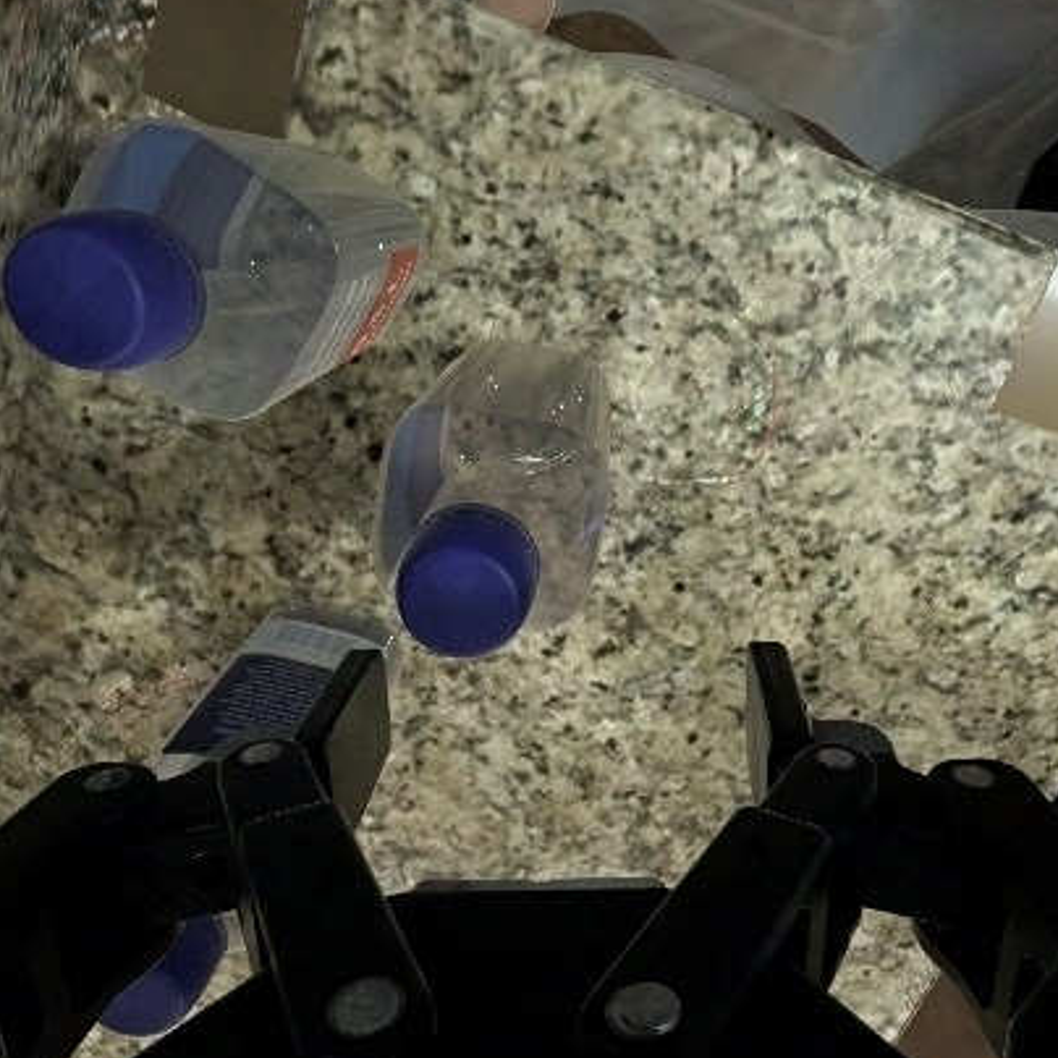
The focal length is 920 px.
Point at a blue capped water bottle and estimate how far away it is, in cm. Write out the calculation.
Location: (535, 433)
Edges: (382, 459), (610, 505)
Apparent size = √((610 - 382)² + (505 - 459)²) = 233 px
Physical size ≈ 6.0 cm
Distance from the camera = focal length × physical size / apparent size = 920 × 6.0 / 233 = 23.7 cm
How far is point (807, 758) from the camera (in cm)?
13.2
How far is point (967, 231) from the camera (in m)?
0.345
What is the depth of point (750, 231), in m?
0.344
